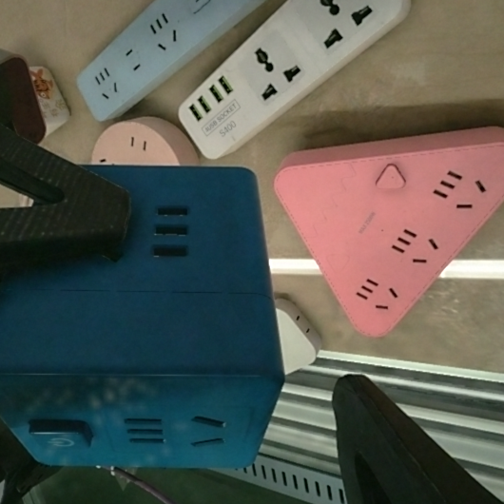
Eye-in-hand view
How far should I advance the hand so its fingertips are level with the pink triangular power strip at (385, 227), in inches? 6.2 in along the approach axis.
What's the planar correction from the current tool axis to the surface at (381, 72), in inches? The move is 5.1 in right and 1.0 in up.
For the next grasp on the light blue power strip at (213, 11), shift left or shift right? For the light blue power strip at (213, 11), it's right.
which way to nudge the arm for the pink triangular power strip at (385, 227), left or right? Right, no doubt.
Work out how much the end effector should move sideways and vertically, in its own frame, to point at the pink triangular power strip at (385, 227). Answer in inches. The alignment correction needed for the pink triangular power strip at (385, 227) in the gripper's own frame is 5.0 in right and 2.2 in down.
